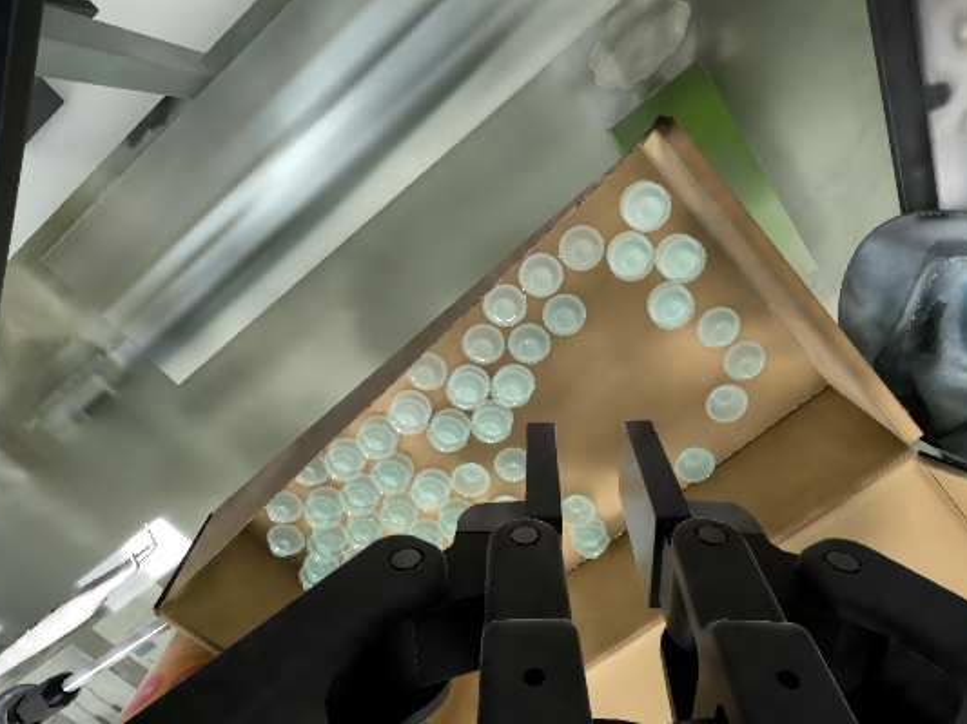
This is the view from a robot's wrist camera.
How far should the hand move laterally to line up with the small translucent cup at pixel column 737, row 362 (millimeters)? To line the gripper up with the small translucent cup at pixel column 737, row 362, it needs to move 52 millimeters to the right.
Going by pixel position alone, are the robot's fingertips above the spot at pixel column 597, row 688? Yes.
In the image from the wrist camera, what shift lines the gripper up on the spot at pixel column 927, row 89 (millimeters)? Centering the claw on the spot at pixel column 927, row 89 means moving it 95 millimeters to the right and 87 millimeters up.
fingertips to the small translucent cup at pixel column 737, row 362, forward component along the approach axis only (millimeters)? Along the tool axis, the small translucent cup at pixel column 737, row 362 sits beyond the tool tip by 46 millimeters.
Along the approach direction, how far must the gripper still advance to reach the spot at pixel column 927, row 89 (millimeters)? In the gripper's forward direction, the gap from the tips to the spot at pixel column 927, row 89 measures 50 millimeters.
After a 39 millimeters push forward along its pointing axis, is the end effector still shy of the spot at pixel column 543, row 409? yes
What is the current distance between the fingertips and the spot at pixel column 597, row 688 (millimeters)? Straight-line range from the fingertips to the spot at pixel column 597, row 688: 91 millimeters.
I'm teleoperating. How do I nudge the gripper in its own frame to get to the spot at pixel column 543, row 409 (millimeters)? The fingertips will meet the spot at pixel column 543, row 409 after a gripper-frame move of 9 millimeters to the left, 10 millimeters down and 51 millimeters forward.
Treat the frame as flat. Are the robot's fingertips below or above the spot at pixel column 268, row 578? The robot's fingertips appear above the spot at pixel column 268, row 578 in the frame.
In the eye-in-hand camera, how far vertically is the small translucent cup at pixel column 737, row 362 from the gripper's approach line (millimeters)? To bring the jaws onto the small translucent cup at pixel column 737, row 362 vertically in the wrist view, the gripper should travel 9 millimeters up.
